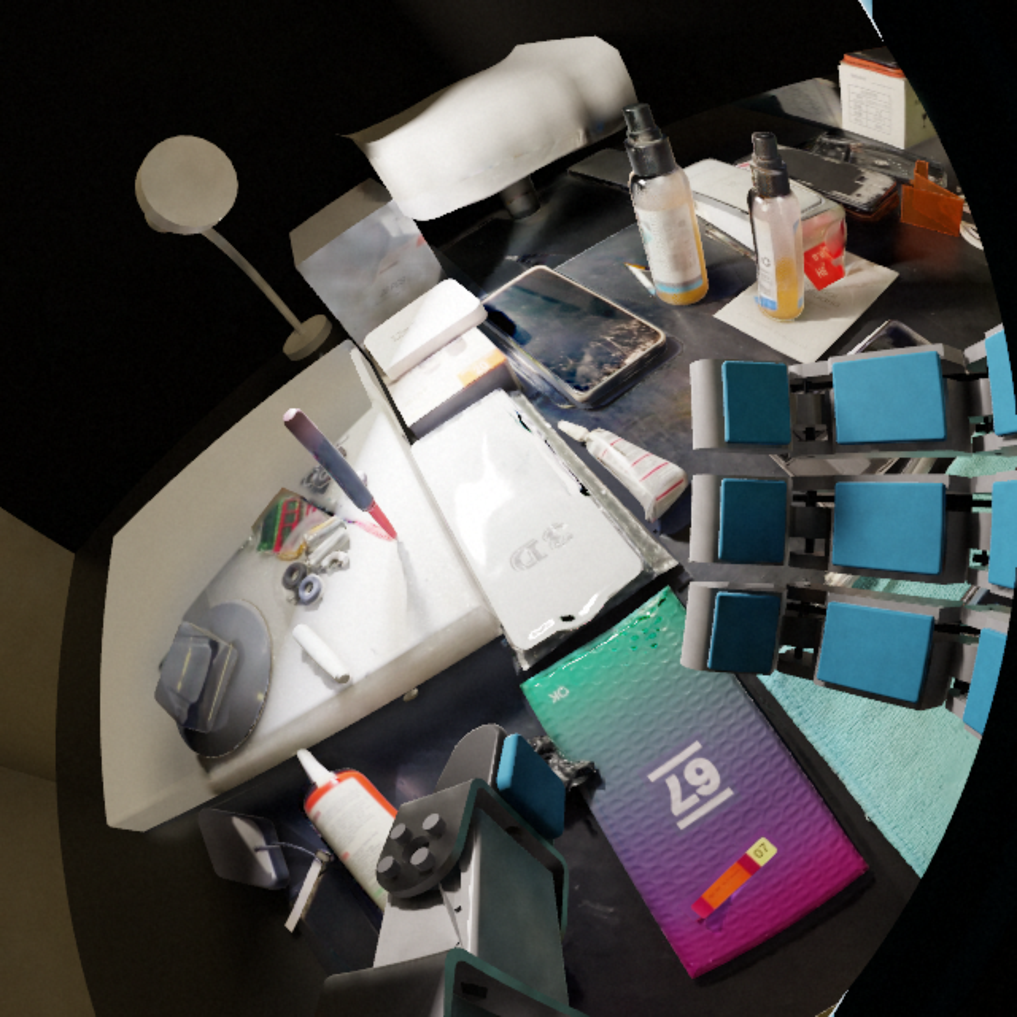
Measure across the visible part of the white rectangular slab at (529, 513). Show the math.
Real span: about 7.5 cm
Opposite edges: (465, 556), (579, 480)
Span in pixels = sqrt((579 - 465)^2 + (556 - 480)^2) = 137 px
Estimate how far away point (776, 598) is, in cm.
12.2
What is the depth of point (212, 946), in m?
0.211
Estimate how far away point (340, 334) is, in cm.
51.0
